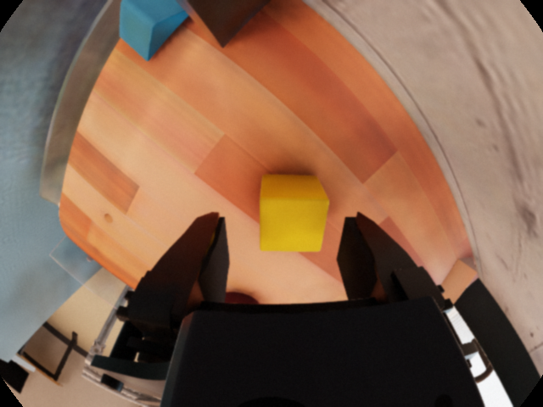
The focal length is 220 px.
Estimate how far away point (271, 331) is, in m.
0.017
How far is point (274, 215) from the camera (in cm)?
9.5
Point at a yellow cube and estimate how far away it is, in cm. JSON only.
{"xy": [299, 205], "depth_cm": 9.3}
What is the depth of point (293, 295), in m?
0.164
